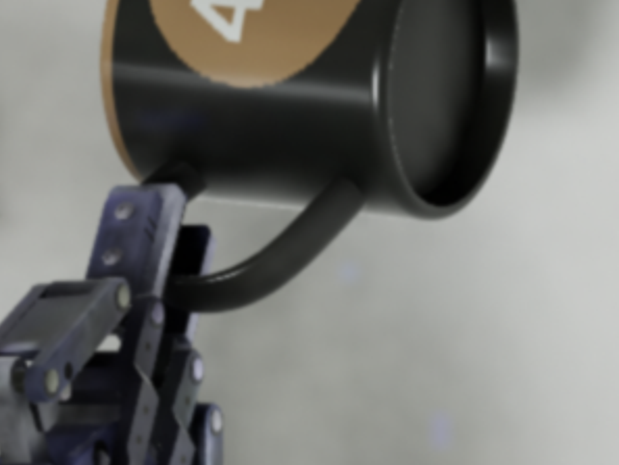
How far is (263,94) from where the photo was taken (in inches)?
43.10

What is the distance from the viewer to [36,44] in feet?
4.12

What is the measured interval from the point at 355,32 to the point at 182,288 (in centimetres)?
8.7

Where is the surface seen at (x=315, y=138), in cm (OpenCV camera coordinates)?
(0.2, -2.6, 109.2)

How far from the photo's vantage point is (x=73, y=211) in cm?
122.6

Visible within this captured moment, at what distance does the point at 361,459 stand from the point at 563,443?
6.1cm

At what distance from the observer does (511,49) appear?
3.765 feet

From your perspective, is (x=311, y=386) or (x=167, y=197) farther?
(x=311, y=386)

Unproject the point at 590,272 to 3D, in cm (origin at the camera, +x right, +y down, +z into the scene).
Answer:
(8.7, 1.2, 121.4)

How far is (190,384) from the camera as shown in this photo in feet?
3.63

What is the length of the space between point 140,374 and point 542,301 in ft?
0.60

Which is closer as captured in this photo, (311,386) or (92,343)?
(92,343)

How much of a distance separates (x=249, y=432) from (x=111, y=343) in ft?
0.17

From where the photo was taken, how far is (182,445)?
3.583 ft

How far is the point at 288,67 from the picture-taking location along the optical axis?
108.9 cm

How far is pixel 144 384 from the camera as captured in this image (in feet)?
3.51
